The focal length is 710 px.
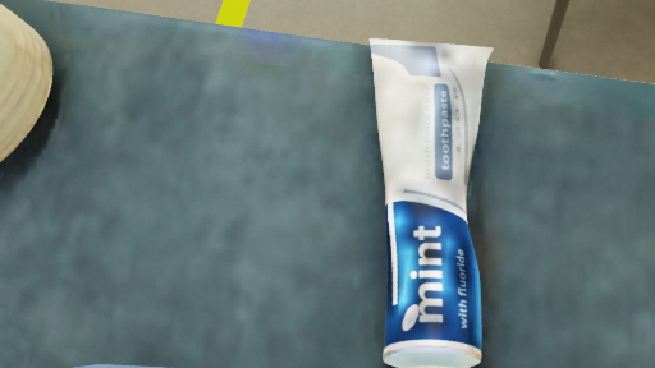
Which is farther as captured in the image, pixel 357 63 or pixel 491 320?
pixel 357 63

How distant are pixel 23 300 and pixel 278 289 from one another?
4.46 inches

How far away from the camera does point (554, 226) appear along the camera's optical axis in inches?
11.76

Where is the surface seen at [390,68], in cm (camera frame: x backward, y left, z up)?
(-32.9, -2.9, 5.3)

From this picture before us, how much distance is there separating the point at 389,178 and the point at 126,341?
0.131m

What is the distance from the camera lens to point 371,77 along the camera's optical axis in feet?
1.107

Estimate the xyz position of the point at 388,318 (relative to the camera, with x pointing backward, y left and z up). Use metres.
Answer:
(-0.269, -0.023, -0.051)

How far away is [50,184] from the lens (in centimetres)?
33.4

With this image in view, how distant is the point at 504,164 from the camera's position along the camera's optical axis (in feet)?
1.025

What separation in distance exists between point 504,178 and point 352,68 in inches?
3.52

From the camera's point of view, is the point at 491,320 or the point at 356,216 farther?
the point at 356,216

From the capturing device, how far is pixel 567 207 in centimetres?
30.1

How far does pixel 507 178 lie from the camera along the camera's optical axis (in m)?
0.310

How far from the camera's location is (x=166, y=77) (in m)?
0.351

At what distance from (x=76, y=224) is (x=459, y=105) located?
18.1 centimetres

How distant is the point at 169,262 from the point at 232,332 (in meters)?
0.043

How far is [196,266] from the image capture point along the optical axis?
310 millimetres

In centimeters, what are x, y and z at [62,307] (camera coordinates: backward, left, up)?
(-31.0, 11.5, -5.4)

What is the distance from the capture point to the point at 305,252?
1.007ft

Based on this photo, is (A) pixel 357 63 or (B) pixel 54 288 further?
(A) pixel 357 63

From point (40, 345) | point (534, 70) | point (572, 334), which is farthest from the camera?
point (534, 70)

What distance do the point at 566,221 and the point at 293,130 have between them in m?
0.127

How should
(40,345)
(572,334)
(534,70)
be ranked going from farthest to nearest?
1. (534,70)
2. (40,345)
3. (572,334)
